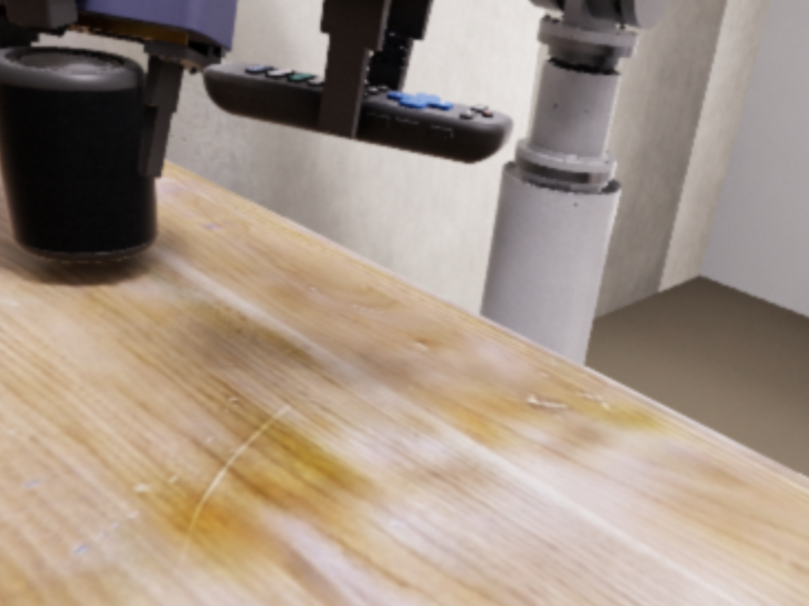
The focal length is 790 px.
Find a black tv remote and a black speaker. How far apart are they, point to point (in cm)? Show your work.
Black tv remote: at (392, 122), depth ≈ 33.3 cm
Black speaker: at (45, 155), depth ≈ 41.2 cm
Offset in the image plane ≈ 19.1 cm
Depth offset = 41.2 − 33.3 = 7.9 cm
Straight-line distance = √(offset in the image plane² + depth offset²) = √(19.1² + 7.9²) = 20.7 cm
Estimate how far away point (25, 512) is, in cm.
28.9
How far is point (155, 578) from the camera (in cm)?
27.0
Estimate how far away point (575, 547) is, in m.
0.315
